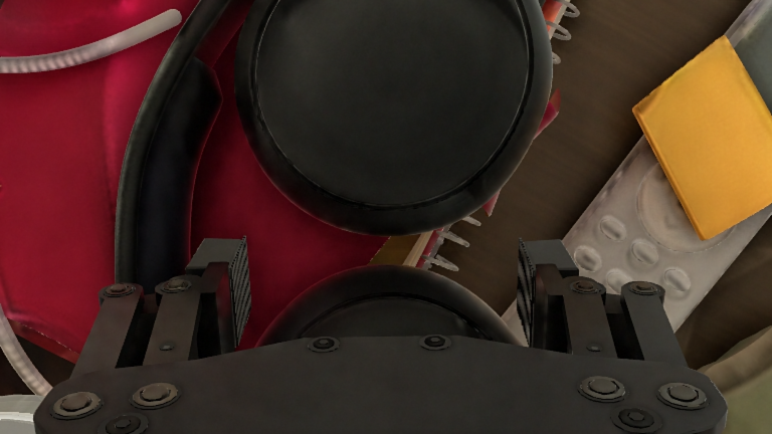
Query: Is the gripper more to the left than point (119, 207) is? Answer yes or no.
Result: No
Query: what's the in-plane offset to the white cable at (58, 58) from the tool tip's line
Spell it out.
Result: Seventy-nine millimetres left, thirty-nine millimetres up
Query: Relative to the claw's center line in the wrist camera, how far up or down is point (119, 207)? Spell it out.
Result: Twelve millimetres up
